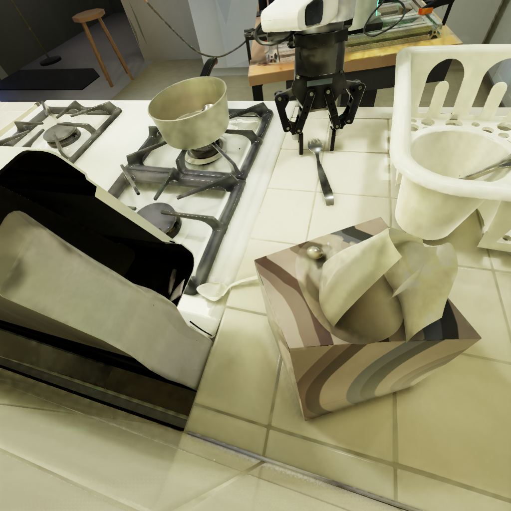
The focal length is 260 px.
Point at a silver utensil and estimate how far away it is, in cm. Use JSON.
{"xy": [316, 146], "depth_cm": 47.2}
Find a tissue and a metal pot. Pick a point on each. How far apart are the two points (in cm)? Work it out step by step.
Tissue: pixel (420, 269), depth ≈ 14.2 cm
Metal pot: pixel (178, 102), depth ≈ 55.7 cm
Difference across the image ≈ 41.5 cm
Depth difference = 55.7 - 14.2 = 41.5 cm
Straight-line distance = √(difference across the image² + depth difference²) = √(41.5² + 41.5²) = 58.7 cm
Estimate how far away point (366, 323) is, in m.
0.170
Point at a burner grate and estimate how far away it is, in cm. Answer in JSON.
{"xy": [258, 113], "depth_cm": 57.7}
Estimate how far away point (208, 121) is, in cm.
46.8
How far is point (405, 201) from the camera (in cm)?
32.0
